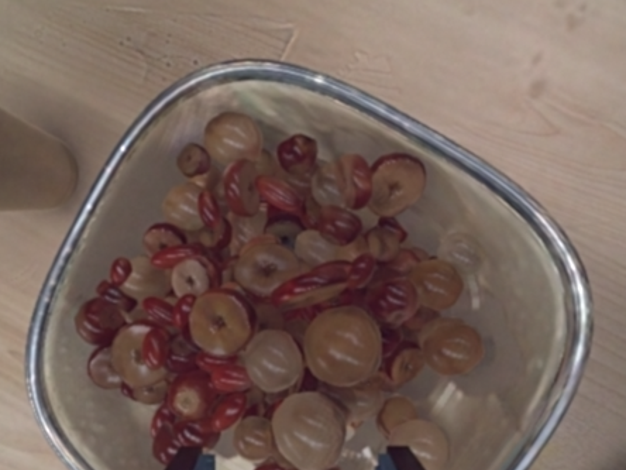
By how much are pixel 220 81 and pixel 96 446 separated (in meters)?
0.121

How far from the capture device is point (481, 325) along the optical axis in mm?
122

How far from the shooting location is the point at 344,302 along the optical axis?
4.16 inches

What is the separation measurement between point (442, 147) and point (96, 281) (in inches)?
4.48

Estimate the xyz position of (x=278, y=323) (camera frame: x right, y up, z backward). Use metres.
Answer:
(-0.010, -0.025, -0.099)

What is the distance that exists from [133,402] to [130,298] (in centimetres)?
4.6

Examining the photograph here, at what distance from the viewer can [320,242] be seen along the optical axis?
11.0 centimetres

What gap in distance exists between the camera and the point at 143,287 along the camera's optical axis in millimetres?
113

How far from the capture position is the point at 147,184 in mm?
115

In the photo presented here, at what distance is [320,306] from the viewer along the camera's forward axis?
10.6 cm

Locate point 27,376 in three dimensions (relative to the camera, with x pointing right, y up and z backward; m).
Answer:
(-0.089, -0.044, -0.104)

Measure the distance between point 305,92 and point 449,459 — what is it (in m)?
0.117

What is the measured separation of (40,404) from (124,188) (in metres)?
0.073

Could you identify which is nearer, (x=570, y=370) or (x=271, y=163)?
(x=570, y=370)

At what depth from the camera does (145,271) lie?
114 mm

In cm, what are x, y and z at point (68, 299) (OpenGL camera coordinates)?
(-7.8, -2.1, -10.9)

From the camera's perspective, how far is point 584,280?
9.5cm

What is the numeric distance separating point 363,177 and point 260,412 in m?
0.082

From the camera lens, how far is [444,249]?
0.115 m
